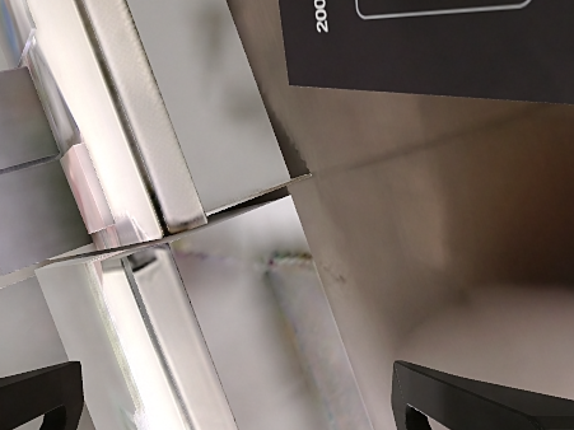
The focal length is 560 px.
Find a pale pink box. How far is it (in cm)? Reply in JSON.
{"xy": [79, 169], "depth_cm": 49.0}
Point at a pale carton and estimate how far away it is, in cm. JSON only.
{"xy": [21, 221], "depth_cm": 54.2}
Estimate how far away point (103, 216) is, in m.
0.486
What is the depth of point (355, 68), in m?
0.244
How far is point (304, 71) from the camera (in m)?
0.272
